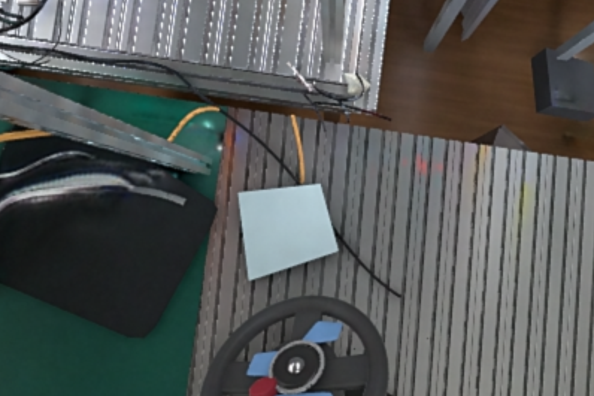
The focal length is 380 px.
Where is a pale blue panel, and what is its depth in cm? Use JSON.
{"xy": [276, 223], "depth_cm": 64.9}
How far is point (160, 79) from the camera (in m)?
0.630
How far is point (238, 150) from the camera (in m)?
0.675
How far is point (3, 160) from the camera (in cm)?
63.8
